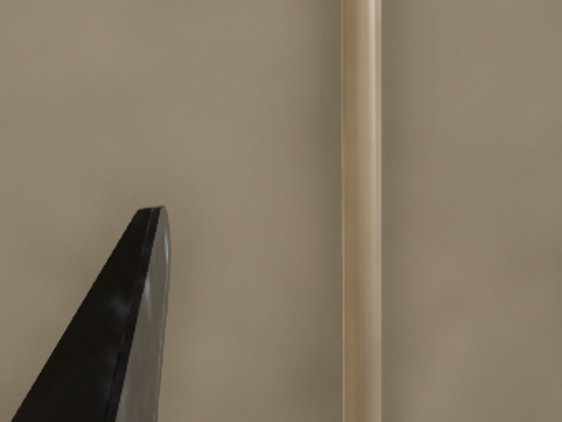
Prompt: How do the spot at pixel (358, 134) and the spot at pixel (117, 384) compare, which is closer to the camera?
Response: The spot at pixel (117, 384)

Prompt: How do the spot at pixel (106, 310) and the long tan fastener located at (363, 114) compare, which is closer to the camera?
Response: The spot at pixel (106, 310)

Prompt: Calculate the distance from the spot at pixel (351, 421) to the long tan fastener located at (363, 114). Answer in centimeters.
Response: Around 2.9 cm

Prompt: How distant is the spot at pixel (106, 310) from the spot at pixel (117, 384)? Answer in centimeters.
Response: Around 0.8 cm

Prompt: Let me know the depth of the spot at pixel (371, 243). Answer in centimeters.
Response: Around 13.2 cm

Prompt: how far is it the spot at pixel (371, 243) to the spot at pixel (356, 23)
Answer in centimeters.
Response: Around 2.0 cm

